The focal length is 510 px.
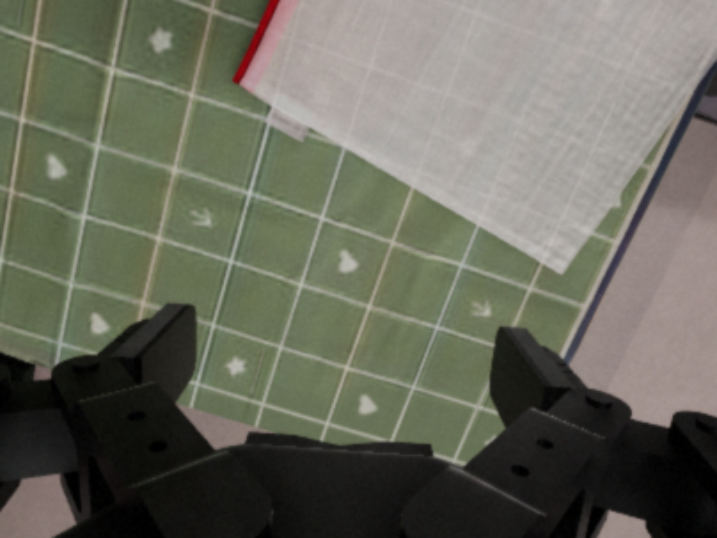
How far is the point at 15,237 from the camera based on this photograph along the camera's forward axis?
34.5 cm

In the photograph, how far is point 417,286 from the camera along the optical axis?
0.354 m

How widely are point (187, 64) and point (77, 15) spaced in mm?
70

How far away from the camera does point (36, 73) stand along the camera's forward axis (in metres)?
0.316

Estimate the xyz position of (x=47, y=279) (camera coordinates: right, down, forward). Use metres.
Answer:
(-0.216, 0.007, 0.354)

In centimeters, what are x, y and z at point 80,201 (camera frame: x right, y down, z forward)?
(-18.4, -4.5, 33.8)

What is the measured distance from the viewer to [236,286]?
0.354m

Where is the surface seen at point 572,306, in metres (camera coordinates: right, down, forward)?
(0.148, 0.026, 0.357)

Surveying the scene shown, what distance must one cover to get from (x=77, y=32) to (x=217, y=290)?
18.1 cm

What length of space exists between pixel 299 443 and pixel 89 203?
31.3 cm

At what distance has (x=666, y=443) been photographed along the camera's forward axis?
99 millimetres

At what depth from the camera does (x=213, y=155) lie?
32.9 centimetres

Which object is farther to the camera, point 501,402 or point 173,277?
point 173,277

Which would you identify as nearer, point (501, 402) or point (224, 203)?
point (501, 402)

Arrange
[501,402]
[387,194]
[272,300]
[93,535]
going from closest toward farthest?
1. [93,535]
2. [501,402]
3. [387,194]
4. [272,300]

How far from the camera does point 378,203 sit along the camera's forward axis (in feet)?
1.107

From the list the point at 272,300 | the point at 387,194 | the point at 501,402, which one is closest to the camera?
the point at 501,402

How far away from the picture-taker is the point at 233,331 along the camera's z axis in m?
0.364

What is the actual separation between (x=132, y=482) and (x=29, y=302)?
35.9 cm

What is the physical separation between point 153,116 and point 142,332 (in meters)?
0.245

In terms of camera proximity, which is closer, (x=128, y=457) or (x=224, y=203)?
(x=128, y=457)

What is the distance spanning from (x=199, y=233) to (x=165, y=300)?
5.6cm

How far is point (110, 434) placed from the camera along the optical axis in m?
0.072
